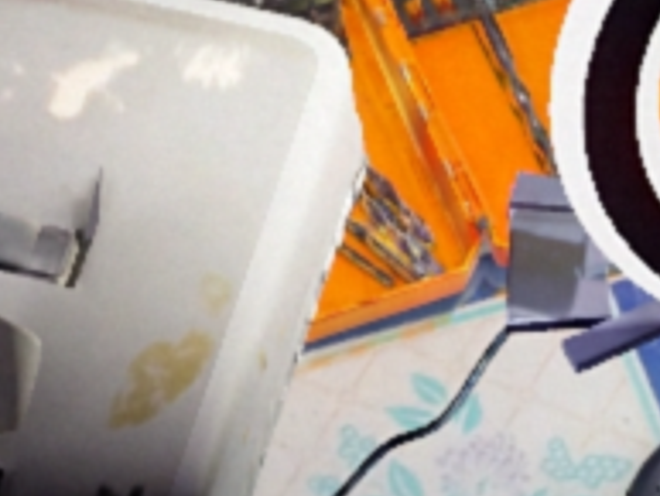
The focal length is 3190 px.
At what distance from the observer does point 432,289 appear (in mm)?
1491

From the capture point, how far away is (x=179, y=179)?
129.7 centimetres

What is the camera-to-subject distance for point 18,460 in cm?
123.3

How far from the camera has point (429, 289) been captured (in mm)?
1489

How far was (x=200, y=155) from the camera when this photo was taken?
1303mm

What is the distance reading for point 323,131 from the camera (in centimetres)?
131.1

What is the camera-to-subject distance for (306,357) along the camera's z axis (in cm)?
149.3

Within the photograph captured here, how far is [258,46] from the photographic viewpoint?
133.0 centimetres

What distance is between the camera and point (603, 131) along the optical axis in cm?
109.2
